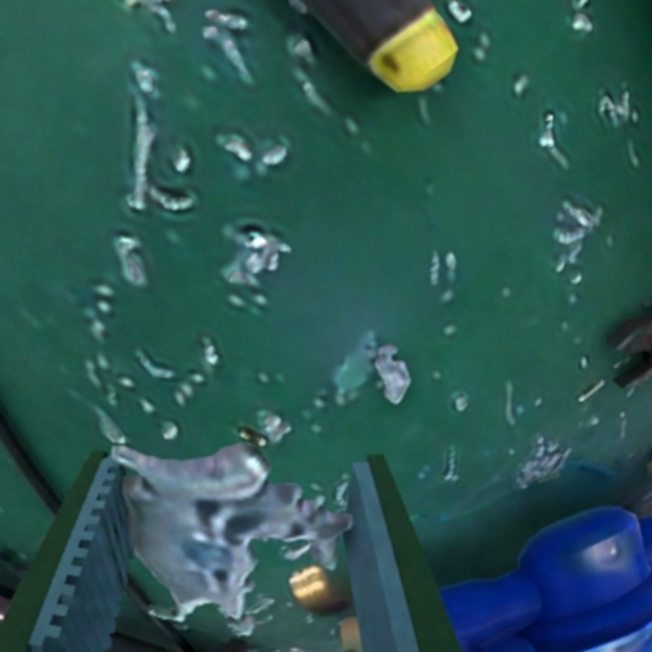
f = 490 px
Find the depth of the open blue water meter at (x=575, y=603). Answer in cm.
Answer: Approx. 16.1 cm
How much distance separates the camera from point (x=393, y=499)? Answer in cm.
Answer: Approx. 8.6 cm
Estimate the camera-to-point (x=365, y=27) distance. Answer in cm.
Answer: Approx. 10.5 cm
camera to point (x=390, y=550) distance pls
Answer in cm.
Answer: Approx. 7.6 cm
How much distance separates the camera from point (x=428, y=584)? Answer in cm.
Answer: Approx. 6.8 cm
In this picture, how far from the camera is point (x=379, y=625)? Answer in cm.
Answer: Approx. 6.8 cm
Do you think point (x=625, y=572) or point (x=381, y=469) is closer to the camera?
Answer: Point (x=381, y=469)
